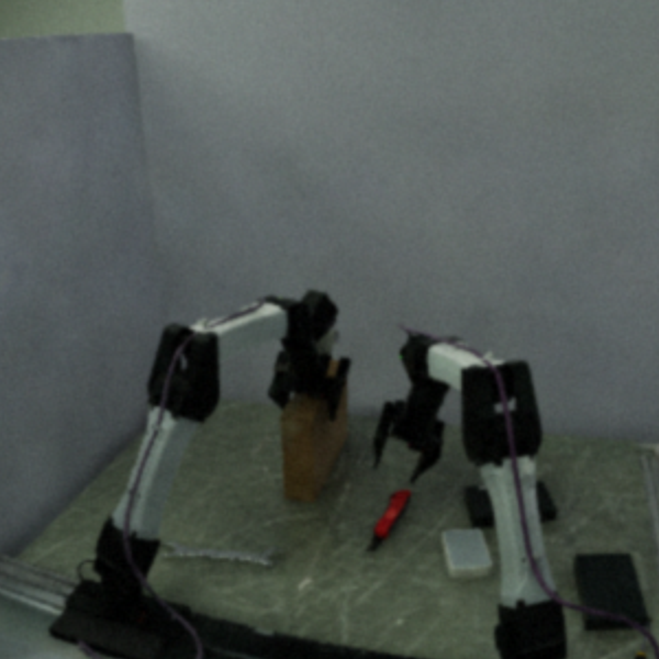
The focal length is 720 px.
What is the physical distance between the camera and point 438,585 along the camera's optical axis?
113.1cm

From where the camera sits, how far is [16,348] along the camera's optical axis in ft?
3.871

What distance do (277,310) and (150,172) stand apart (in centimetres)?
66.0

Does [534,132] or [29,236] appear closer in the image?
[29,236]

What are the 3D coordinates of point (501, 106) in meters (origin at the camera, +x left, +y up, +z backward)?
(-0.347, 0.433, -1.341)

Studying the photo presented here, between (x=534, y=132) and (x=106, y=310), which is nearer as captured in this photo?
(x=534, y=132)

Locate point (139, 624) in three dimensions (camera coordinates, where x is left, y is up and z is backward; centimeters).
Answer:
(28.0, -45.8, -100.9)

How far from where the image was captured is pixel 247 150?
1.528m

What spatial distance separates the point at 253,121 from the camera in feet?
4.912

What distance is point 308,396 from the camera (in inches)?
52.05

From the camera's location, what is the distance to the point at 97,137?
137.3 cm

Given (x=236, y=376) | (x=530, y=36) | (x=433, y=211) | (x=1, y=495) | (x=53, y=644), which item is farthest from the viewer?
(x=236, y=376)

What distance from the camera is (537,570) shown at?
33.50 inches

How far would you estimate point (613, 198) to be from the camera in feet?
4.422

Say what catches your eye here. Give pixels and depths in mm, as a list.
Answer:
- white rounded box (455, 545): 1190 mm

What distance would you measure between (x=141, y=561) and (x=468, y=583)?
0.529m

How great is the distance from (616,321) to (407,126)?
60.1 cm

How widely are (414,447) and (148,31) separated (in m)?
1.068
